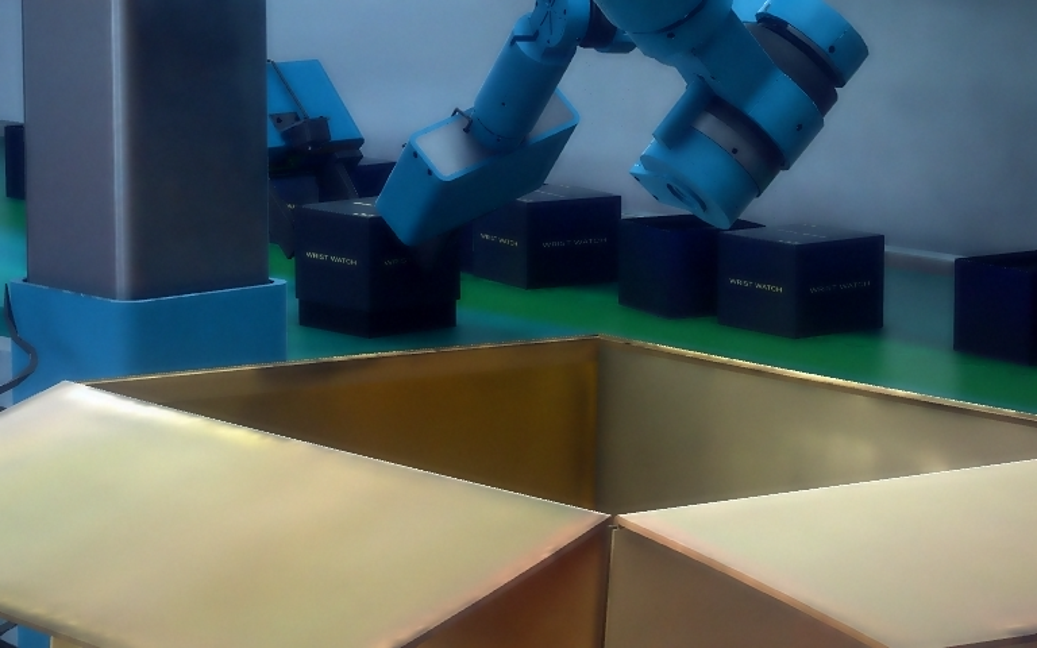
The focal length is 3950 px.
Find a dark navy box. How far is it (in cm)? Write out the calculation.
Position in the image: (778, 273)
Endpoints: (718, 280), (884, 280)
Span in the image = 884 − 718 = 166 px
Real span ≈ 12.9 cm
Depth = focal length × real span ÷ span in the image = 3950 × 12.9 ÷ 166 = 307.0 cm
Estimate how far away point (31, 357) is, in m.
2.590
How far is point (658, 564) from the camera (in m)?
1.948
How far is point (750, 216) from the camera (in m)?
3.554
